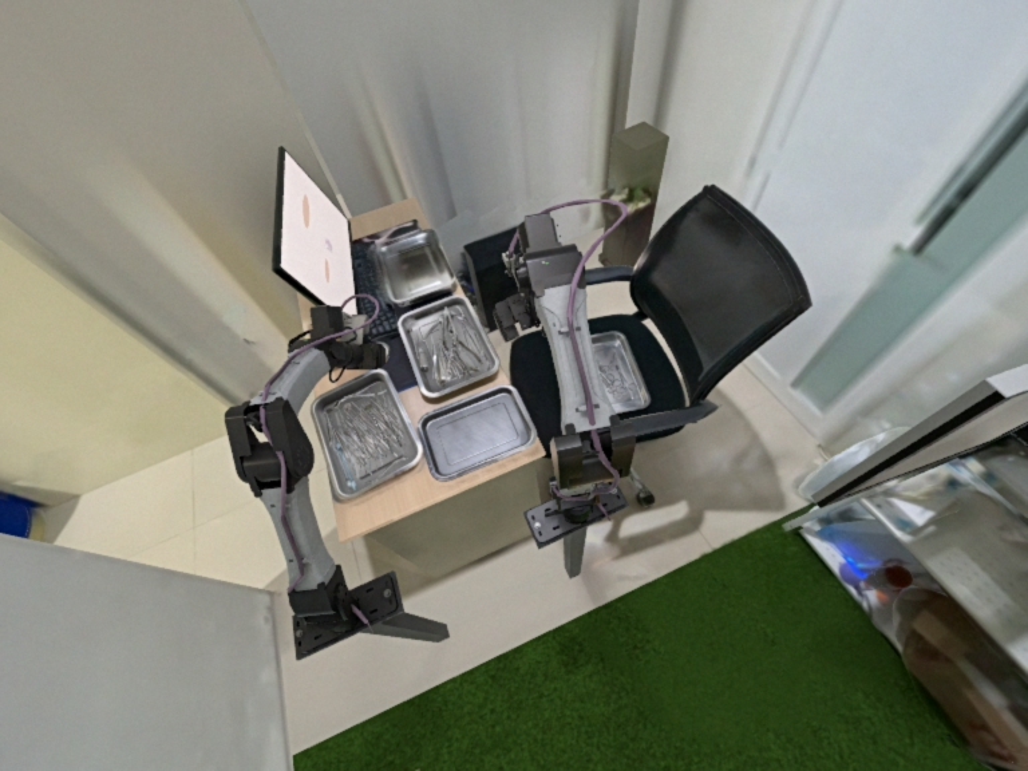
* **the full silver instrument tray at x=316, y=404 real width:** 21.6cm
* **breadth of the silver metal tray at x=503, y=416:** 26.0cm
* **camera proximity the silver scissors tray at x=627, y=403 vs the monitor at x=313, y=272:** the monitor
